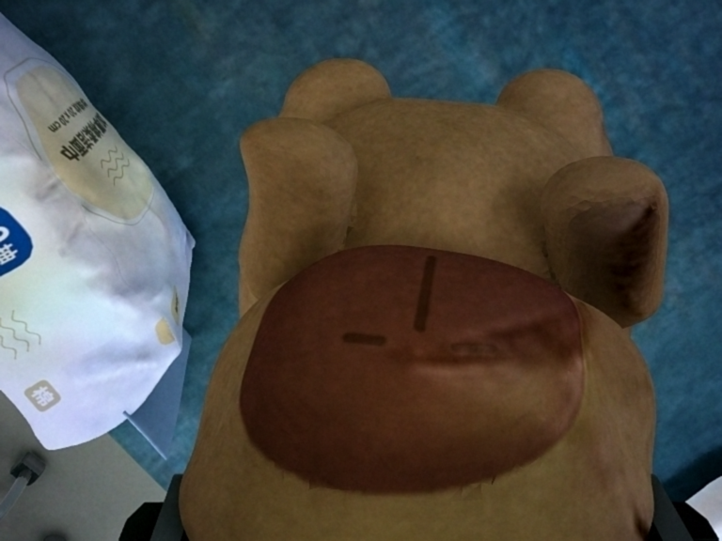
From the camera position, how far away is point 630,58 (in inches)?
17.98

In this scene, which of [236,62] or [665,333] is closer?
[236,62]

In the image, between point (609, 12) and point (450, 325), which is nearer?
point (450, 325)

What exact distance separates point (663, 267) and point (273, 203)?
0.085m

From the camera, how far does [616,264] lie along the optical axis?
17.0cm

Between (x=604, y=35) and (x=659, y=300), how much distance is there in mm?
307

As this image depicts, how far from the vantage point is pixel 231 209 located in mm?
479

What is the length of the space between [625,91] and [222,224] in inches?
9.50

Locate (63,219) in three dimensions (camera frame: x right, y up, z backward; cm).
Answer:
(-13.0, 2.2, -36.2)

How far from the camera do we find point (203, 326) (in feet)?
1.656

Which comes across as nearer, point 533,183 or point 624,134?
point 533,183

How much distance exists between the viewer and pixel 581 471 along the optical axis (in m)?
0.125

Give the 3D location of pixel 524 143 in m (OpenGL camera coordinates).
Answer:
(0.041, 0.032, -0.207)

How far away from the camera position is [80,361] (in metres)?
0.382

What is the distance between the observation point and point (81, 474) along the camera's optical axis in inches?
55.36

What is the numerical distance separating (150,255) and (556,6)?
251 mm

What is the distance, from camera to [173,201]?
476mm

